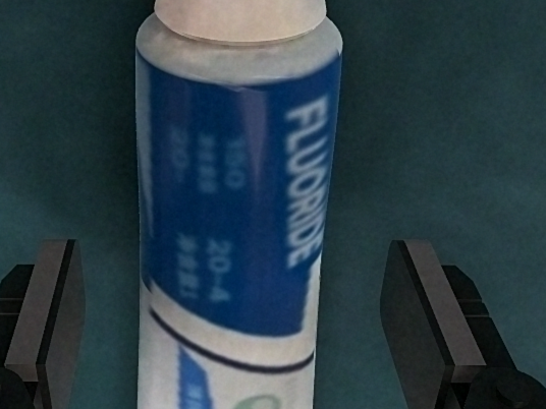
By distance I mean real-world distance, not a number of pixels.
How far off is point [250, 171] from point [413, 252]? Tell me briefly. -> Somewhere around 42 mm.
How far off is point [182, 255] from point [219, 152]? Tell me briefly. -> Somewhere around 26 mm.
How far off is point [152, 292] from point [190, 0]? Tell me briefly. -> Somewhere around 63 mm.
